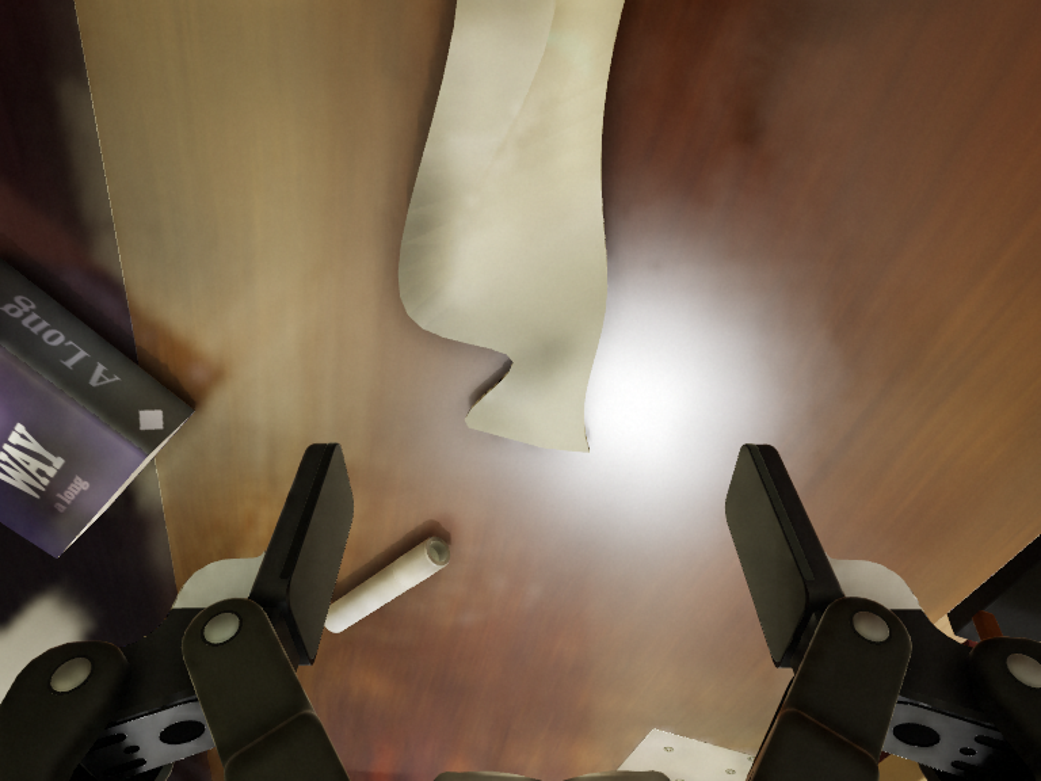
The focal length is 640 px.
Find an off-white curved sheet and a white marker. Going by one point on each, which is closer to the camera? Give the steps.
Off-white curved sheet: at (476, 259), depth ~ 18.4 cm
White marker: at (388, 590), depth ~ 28.2 cm
Comparison: 18.4 < 28.2
Closer: off-white curved sheet
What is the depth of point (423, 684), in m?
0.355
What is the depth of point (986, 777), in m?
0.094
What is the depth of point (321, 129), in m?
0.179
